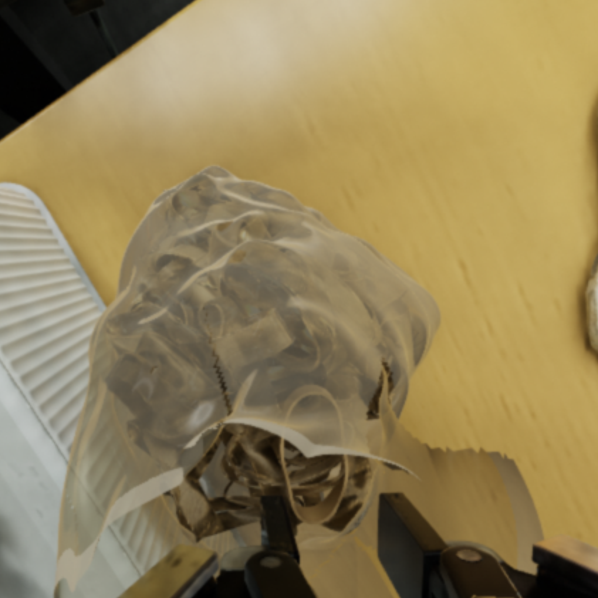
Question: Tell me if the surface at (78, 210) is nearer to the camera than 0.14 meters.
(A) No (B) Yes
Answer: (A)

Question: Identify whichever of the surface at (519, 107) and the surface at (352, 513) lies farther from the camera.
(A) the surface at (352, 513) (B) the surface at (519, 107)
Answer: (B)

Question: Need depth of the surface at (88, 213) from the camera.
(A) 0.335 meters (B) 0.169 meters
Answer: (A)

